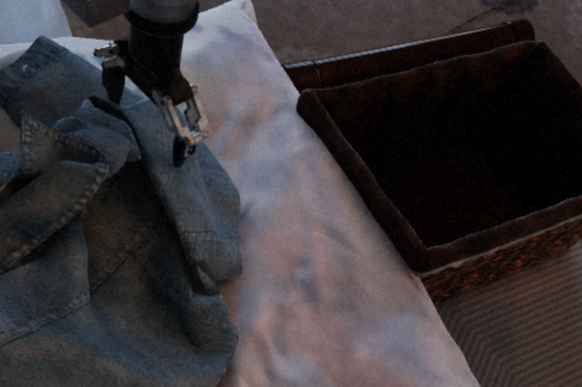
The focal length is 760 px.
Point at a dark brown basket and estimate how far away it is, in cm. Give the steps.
Position in the image: (505, 195)
Endpoints: (422, 67), (555, 255)
Size in the image = sqrt((555 - 422)^2 + (255 - 67)^2) = 230 px
True size: about 35.5 cm
Depth = focal length * true size / size in the image = 760 * 35.5 / 230 = 117.3 cm
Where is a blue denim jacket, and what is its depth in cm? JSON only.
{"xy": [60, 379], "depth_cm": 66.2}
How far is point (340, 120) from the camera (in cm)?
106.1
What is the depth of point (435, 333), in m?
0.92
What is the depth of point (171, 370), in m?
0.75
